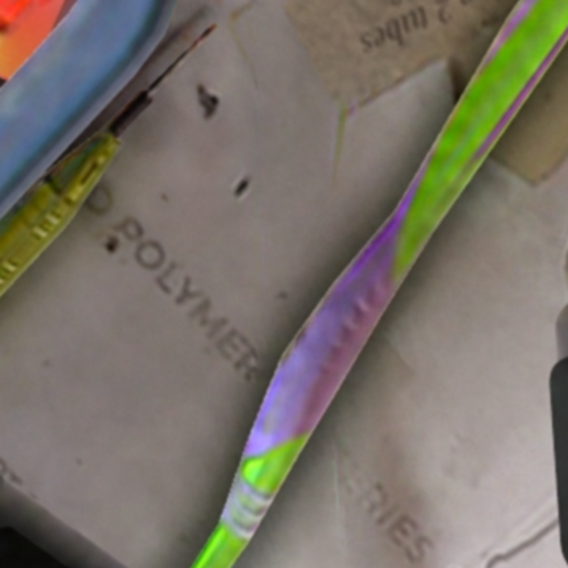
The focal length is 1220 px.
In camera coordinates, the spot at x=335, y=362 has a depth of 20.1 centimeters.
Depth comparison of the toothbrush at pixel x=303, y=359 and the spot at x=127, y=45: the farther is the toothbrush at pixel x=303, y=359.
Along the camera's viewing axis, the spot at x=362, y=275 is 19.8 centimeters out.
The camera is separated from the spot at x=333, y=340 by 19.9 centimeters.
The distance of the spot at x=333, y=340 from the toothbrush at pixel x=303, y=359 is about 0.6 centimeters.
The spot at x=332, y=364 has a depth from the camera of 20.1 centimeters.
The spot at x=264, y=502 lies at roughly 20.8 centimeters from the camera.
